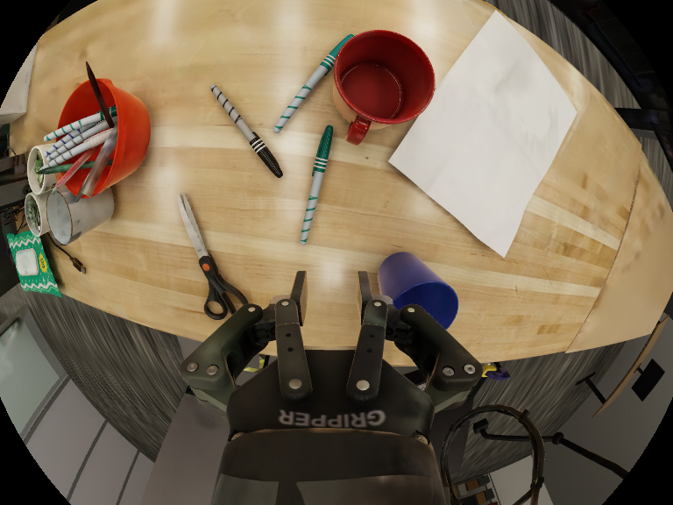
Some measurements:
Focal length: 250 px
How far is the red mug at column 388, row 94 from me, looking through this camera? 23.5 centimeters.
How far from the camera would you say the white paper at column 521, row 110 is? 23.8 centimeters.
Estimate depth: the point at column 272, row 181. 27.4 centimeters.
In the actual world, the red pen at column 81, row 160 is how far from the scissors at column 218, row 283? 25.1 centimeters.
